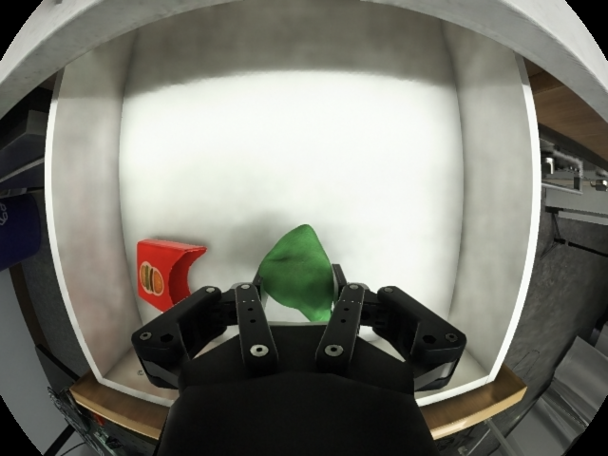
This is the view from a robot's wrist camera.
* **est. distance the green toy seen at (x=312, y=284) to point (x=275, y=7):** 11 inches
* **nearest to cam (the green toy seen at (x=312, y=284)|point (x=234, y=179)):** the green toy seen at (x=312, y=284)
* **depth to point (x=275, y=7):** 7 inches
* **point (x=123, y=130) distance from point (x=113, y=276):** 6 inches
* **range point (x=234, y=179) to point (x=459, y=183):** 9 inches
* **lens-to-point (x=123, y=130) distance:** 8 inches
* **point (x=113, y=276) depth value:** 7 inches
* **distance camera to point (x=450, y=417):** 5 inches
